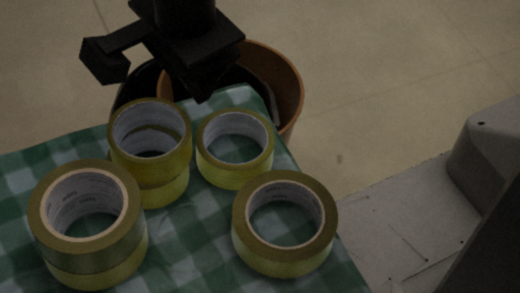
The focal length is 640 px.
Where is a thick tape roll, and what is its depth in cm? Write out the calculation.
Position in the image: (303, 261)
Opposite edges: (284, 170), (284, 278)
Apparent size = 278 - 170 = 108 px
True size ≈ 12.0 cm
Depth = focal length · true size / apparent size = 640 · 12.0 / 108 = 71.1 cm
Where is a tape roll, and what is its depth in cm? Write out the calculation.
Position in the image: (211, 124)
Opposite edges: (235, 107), (235, 190)
Apparent size = 190 - 107 = 83 px
True size ≈ 10.1 cm
Depth = focal length · true size / apparent size = 640 · 10.1 / 83 = 77.9 cm
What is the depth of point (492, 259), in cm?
73.4
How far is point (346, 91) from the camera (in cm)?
143.8
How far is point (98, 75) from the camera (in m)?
0.564
